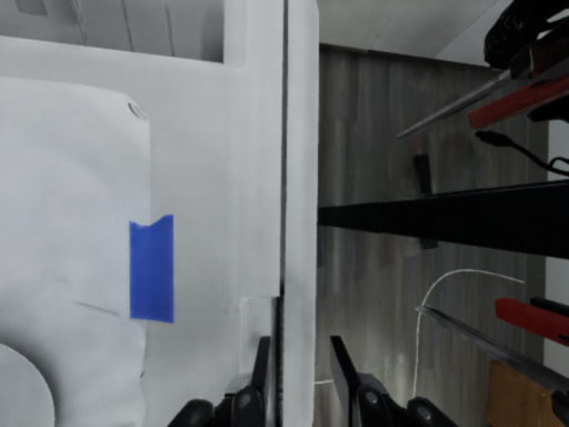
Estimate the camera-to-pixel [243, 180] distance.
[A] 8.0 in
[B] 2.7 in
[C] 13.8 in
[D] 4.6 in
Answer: [D]
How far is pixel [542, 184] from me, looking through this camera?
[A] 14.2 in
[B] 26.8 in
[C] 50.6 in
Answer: [B]
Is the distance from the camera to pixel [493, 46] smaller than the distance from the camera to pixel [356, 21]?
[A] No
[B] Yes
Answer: [B]
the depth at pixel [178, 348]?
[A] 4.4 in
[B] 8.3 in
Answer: [A]
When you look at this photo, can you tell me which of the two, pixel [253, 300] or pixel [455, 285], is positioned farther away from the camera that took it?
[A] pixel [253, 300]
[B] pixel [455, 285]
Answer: [B]
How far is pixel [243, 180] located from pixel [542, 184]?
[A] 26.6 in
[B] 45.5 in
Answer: [B]
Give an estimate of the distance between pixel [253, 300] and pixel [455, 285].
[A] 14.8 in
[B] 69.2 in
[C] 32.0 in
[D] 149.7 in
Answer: [B]
